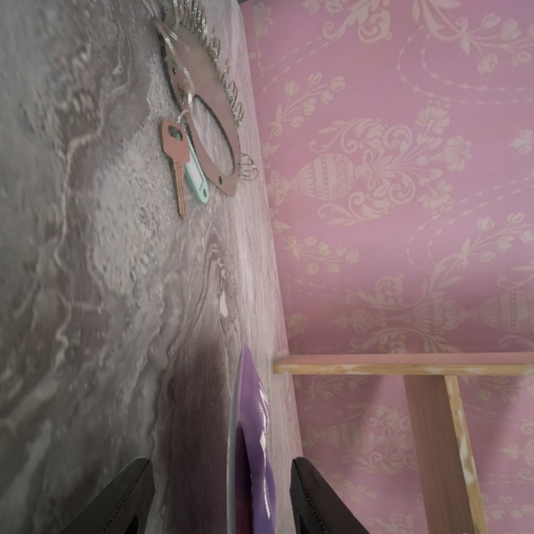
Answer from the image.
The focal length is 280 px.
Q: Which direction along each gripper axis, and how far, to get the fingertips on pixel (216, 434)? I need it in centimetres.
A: 0.7 cm left, 5.9 cm down, 8.2 cm forward
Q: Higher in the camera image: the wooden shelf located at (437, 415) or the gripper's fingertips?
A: the wooden shelf located at (437, 415)
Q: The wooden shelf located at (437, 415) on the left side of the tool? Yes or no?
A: no
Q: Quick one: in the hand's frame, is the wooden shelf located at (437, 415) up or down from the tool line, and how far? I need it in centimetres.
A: 16.6 cm down
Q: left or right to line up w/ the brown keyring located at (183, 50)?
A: left
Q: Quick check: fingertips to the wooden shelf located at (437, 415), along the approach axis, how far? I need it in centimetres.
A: 23.6 cm
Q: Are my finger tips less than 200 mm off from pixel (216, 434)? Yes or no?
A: yes
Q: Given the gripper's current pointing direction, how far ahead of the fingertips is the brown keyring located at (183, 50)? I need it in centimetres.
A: 13.2 cm
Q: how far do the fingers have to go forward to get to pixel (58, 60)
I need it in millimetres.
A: 29 mm
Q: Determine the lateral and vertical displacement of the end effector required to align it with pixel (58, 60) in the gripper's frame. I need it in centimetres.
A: 5.3 cm left, 13.0 cm up
